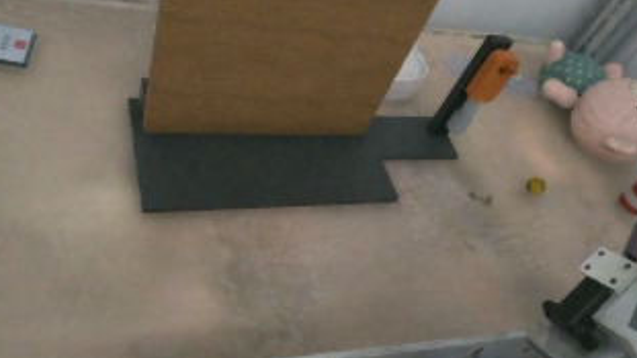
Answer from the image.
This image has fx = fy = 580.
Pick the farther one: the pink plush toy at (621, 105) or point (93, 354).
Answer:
the pink plush toy at (621, 105)
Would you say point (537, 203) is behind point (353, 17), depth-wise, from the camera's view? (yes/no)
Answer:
yes
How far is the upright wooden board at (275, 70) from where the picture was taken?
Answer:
approx. 51.2 cm
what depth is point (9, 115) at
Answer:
approx. 50.2 cm
